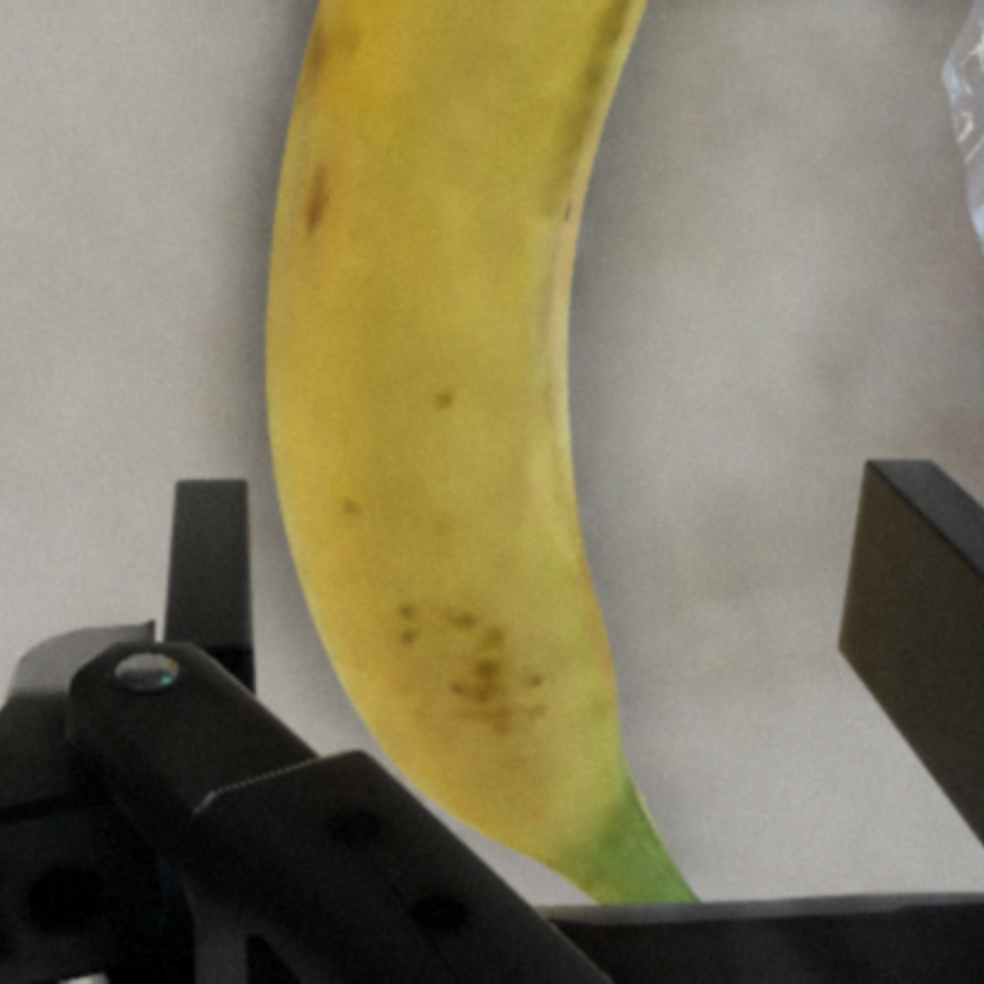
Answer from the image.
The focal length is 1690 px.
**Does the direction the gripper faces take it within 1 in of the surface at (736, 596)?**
no

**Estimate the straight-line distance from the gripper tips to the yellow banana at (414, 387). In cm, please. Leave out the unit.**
4

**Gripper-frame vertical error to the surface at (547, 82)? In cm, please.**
up 4

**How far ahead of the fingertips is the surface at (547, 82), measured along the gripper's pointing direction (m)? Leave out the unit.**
0.04

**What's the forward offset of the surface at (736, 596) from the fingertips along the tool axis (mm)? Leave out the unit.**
72

